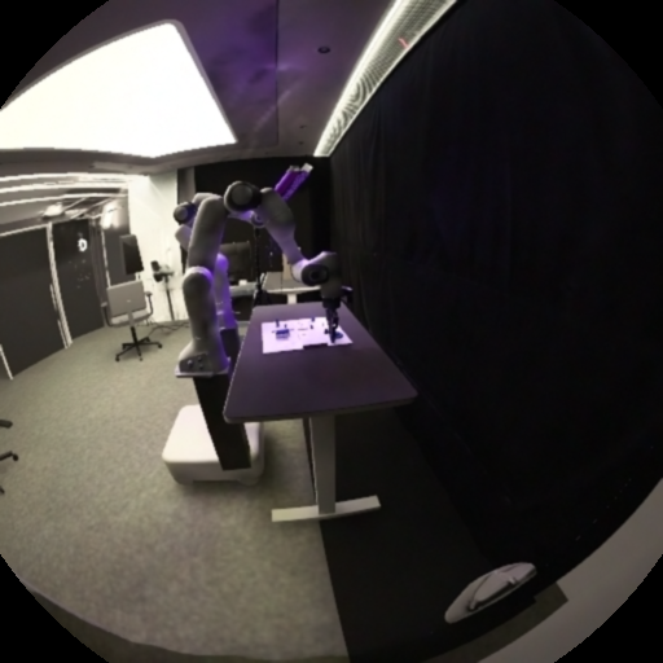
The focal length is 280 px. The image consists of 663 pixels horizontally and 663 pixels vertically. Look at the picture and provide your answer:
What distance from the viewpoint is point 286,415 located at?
2.453 feet

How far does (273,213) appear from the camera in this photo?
869 mm

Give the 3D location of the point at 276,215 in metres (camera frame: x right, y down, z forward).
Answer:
(-0.189, -0.398, 0.875)

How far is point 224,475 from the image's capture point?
1206 millimetres

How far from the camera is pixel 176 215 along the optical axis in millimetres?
1099

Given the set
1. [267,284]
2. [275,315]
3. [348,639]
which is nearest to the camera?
[348,639]

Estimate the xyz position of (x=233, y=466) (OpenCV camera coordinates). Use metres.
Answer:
(-0.454, 0.629, 1.117)

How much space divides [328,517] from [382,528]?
0.262 m

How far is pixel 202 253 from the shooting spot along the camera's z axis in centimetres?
82.4

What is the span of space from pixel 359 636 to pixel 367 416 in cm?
141.1

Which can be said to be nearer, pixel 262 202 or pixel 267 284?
pixel 262 202

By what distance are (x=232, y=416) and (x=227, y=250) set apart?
2038 mm

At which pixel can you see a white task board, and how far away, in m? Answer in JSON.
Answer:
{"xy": [297, 328], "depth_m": 1.356}

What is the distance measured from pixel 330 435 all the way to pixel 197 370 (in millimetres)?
541

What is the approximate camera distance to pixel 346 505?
3.738 feet

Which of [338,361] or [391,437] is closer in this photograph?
[338,361]

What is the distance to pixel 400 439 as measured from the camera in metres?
1.610

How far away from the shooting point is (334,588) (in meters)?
0.753
